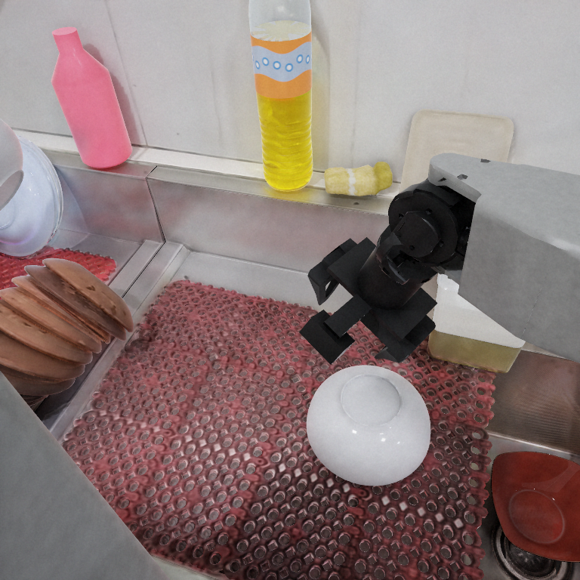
Let me know how far beyond the red perforated mat at 443,522 the pink bottle at 87,112 sits along the viewing direction. Answer: 0.222 m
What is the depth value of the yellow sponge at 342,180? Answer: 0.760 m
How far is the yellow soap bottle at 293,86 from where the picture was taken? Answer: 0.671 m
Taking 0.28 m as the threshold, is the surface at 53,325 beyond it from the camera? Answer yes or no. Answer: Yes
Depth-wise, the surface at 516,444 or the surface at 228,397: which comes first? Answer: The surface at 228,397
From where the camera stands, is the surface at 3,187 or the surface at 528,544 closer? Answer: The surface at 3,187
